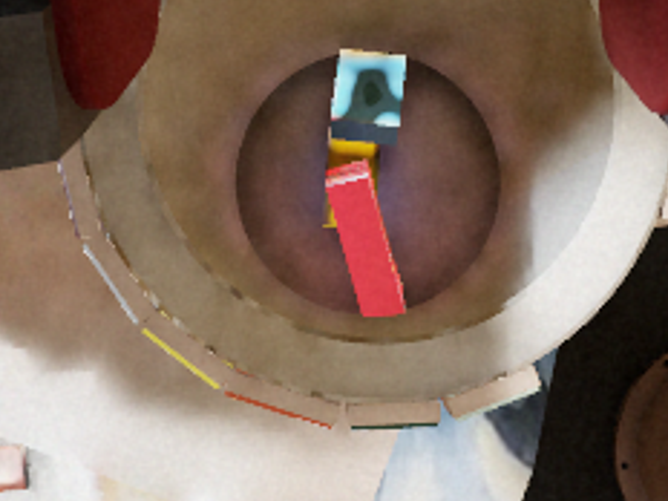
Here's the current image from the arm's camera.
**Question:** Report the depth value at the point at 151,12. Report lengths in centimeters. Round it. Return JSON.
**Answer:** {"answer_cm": 13}

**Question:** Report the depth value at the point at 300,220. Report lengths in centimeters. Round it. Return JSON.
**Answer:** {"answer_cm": 31}

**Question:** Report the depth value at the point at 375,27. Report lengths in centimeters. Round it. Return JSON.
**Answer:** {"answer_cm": 28}

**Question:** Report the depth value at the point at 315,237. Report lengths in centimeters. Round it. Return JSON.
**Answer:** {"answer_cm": 30}

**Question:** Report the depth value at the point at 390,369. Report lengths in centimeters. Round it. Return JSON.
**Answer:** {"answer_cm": 17}

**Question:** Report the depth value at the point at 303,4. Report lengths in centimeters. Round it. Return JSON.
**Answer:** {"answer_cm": 25}

